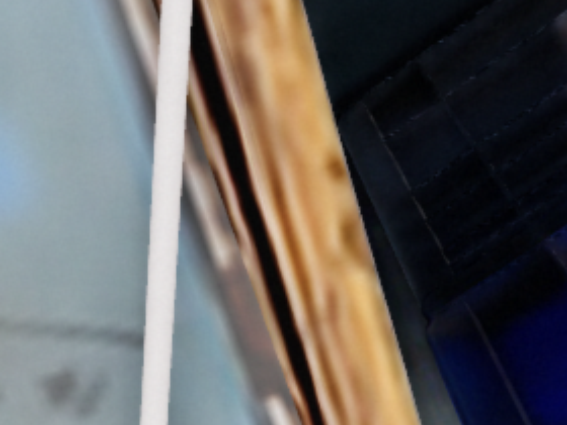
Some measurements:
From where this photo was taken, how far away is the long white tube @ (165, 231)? Approximately 125 millimetres.
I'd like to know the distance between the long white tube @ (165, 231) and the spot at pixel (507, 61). About 798 millimetres, straight-line.
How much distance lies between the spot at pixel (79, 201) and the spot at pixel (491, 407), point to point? About 508 millimetres, straight-line.
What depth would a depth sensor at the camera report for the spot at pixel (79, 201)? I'd estimate 126 millimetres.
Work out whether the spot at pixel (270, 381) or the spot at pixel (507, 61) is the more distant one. It's the spot at pixel (507, 61).
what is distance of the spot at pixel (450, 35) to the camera That's 979 millimetres.
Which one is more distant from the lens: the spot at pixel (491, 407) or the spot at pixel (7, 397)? The spot at pixel (491, 407), I'd say.
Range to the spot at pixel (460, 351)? I'd say 665 millimetres.
